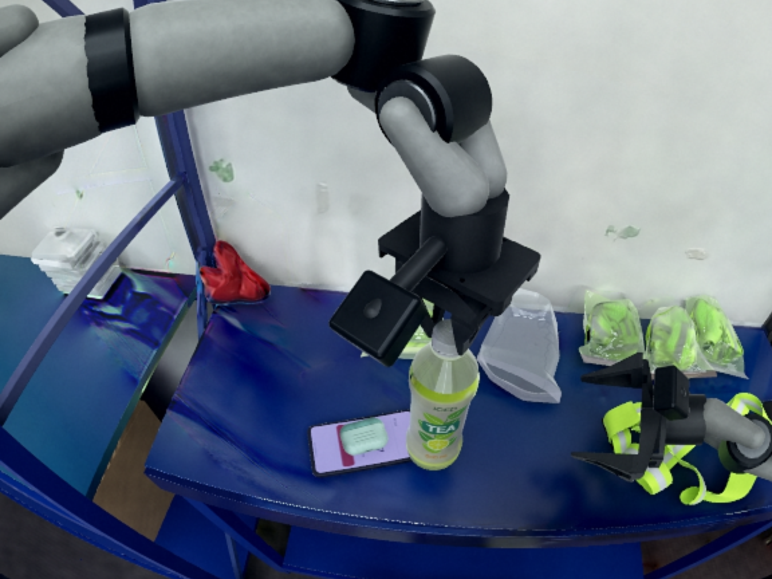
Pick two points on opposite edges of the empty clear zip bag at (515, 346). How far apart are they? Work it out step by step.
Real span ≈ 12.9 cm
Opposite edges: (479, 348), (558, 344)
Span in pixels = √((558 - 479)² + (348 - 344)²) = 79 px
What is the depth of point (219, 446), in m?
0.54
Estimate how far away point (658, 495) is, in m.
0.51
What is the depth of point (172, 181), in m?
0.59
